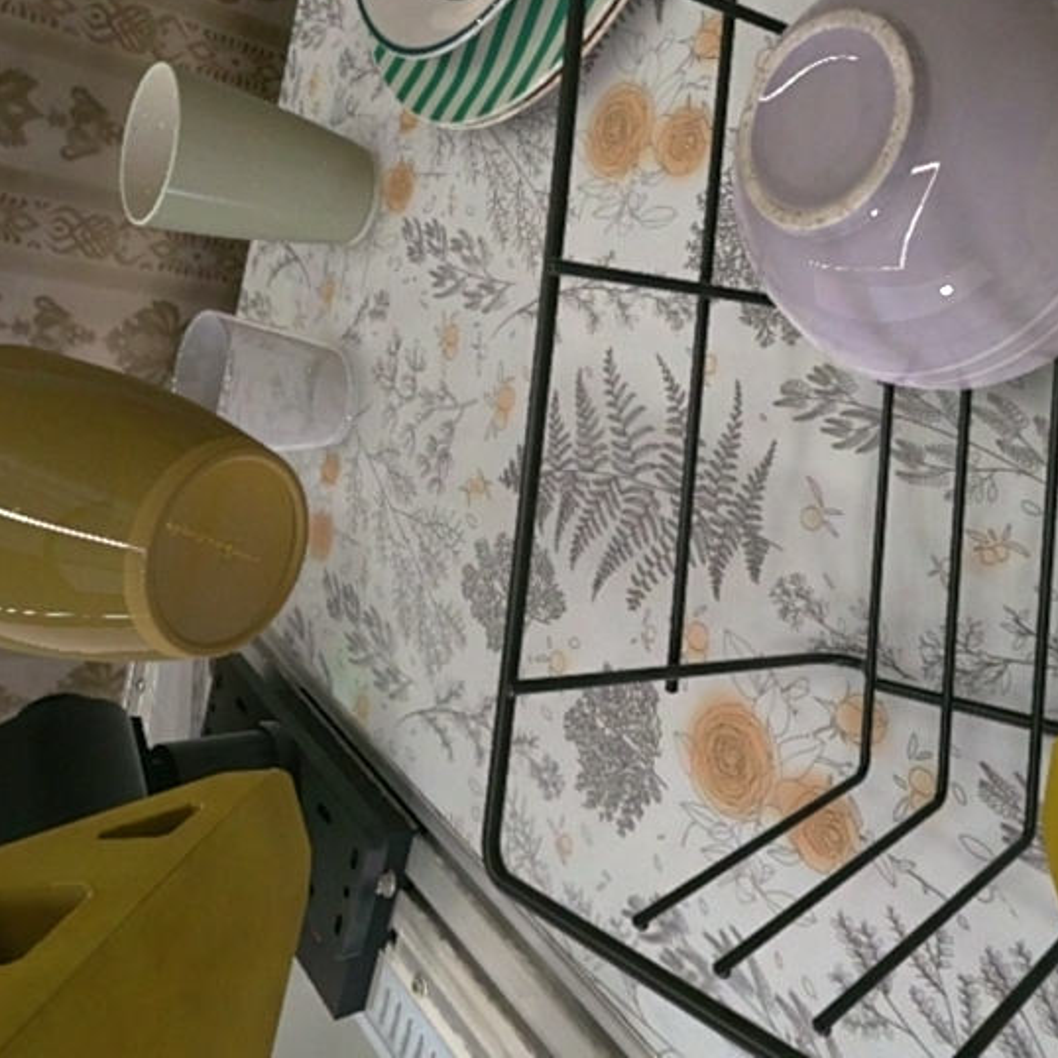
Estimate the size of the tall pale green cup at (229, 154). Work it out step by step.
Physical size ≈ 13.3 cm
Opposite edges: (124, 139), (381, 176)
Size in the image = √((381 − 124)² + (176 − 139)²) = 260 px
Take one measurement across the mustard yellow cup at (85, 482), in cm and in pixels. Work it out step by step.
Physical size ≈ 6.5 cm
Opposite edges: (43, 654), (114, 369)
Size in the image = √((114 − 43)² + (654 − 369)²) = 294 px
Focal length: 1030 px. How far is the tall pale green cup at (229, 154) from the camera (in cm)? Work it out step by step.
Depth = focal length × physical size ÷ size in the image = 1030 × 13.3 ÷ 260 = 52.7 cm
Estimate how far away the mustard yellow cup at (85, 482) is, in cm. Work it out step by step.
Depth = focal length × physical size ÷ size in the image = 1030 × 6.5 ÷ 294 = 22.8 cm
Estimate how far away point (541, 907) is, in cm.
24.4
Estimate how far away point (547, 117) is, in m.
0.466
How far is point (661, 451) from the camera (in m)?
0.396
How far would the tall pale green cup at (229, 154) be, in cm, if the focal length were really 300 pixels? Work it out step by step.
Depth = focal length × physical size ÷ size in the image = 300 × 13.3 ÷ 260 = 15.3 cm
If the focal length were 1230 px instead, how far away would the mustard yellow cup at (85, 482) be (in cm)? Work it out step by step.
Depth = focal length × physical size ÷ size in the image = 1230 × 6.5 ÷ 294 = 27.2 cm
